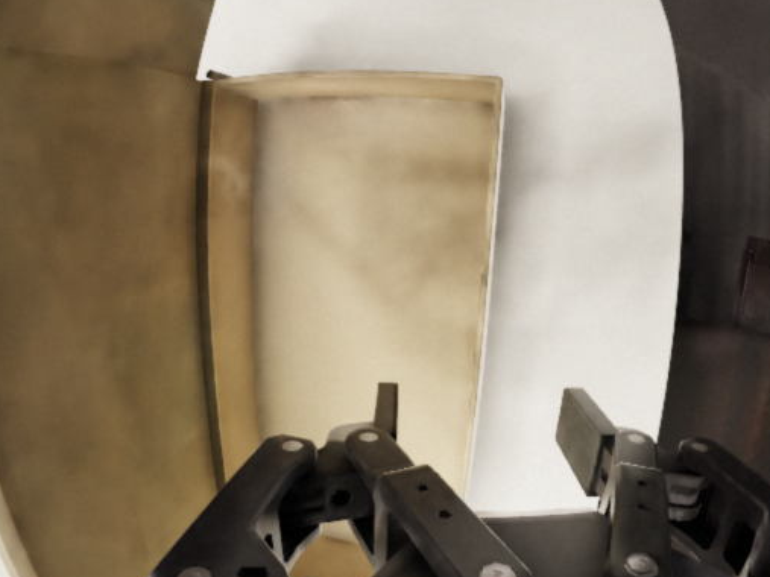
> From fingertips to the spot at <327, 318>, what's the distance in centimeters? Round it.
10 centimetres
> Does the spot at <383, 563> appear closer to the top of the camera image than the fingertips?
no
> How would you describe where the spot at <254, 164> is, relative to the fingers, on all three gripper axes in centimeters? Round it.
10 centimetres left / 9 centimetres up / 9 centimetres forward
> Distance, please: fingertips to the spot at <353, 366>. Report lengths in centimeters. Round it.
9 centimetres
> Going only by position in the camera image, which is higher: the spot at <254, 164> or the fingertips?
the spot at <254, 164>
